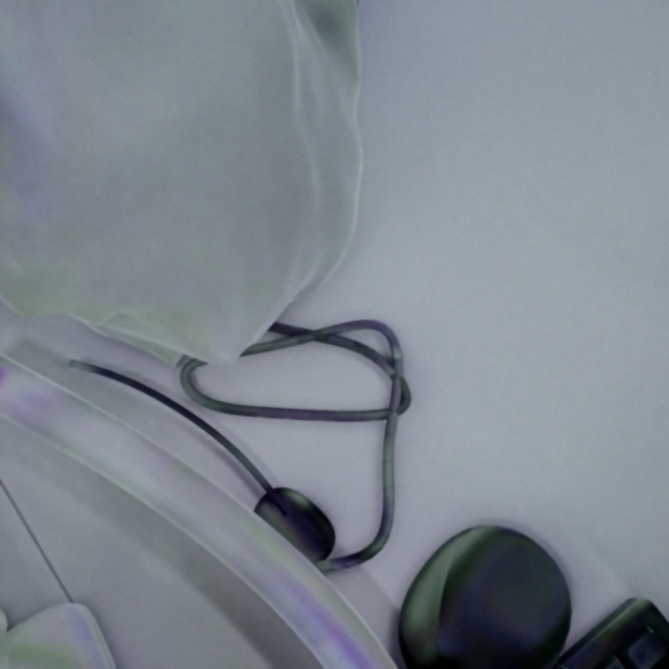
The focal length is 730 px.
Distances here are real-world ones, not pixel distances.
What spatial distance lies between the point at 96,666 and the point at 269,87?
0.917 feet

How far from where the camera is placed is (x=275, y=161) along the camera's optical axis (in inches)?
12.90

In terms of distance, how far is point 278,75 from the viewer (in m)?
0.318

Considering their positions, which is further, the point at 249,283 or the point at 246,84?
the point at 249,283

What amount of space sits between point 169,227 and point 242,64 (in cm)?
7.6

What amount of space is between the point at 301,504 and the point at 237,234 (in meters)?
0.159

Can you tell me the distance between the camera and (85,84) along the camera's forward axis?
0.888 ft

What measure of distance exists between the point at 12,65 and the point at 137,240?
86mm

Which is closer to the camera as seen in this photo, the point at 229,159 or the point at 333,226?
the point at 229,159

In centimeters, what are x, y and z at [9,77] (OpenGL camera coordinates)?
(-11.9, 9.5, -26.8)

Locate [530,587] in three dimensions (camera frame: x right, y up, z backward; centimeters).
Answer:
(10.2, -13.2, -37.9)

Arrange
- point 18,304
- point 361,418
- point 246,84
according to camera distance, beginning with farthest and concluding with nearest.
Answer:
1. point 361,418
2. point 18,304
3. point 246,84

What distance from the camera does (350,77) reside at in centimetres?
43.2

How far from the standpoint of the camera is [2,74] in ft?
0.879

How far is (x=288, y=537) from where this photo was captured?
1.293 feet

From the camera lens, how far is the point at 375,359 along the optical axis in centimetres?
43.3

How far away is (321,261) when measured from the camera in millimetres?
400
